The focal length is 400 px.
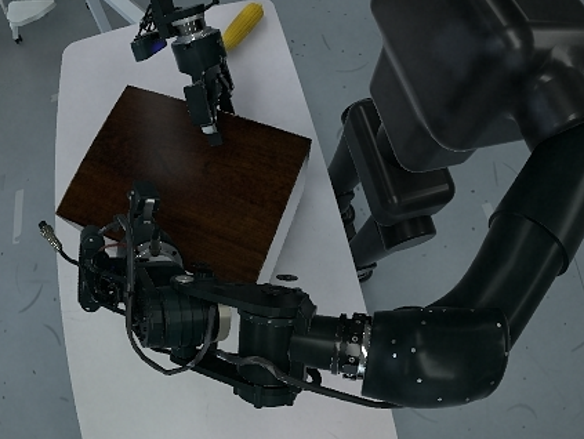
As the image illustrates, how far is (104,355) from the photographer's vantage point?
689 mm

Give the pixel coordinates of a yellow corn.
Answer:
(245, 21)

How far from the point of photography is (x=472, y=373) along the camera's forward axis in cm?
25.3

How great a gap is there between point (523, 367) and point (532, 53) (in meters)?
1.533

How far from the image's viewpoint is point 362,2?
1.995 meters

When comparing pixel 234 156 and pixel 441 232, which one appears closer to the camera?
pixel 234 156

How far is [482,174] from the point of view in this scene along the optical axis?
1683mm

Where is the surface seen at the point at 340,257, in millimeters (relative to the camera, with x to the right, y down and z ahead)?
(93, 73, 770)

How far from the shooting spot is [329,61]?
1.840m

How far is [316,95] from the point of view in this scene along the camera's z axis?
1771 millimetres

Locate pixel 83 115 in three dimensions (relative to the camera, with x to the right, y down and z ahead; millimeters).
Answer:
(-495, -248, 852)

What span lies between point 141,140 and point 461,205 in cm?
141.2

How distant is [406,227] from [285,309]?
57.9 centimetres

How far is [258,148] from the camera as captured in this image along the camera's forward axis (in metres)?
0.606

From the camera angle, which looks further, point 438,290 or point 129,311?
point 438,290

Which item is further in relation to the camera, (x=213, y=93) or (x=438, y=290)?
(x=438, y=290)

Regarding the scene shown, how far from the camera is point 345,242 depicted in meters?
0.780

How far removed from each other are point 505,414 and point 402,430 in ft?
1.497
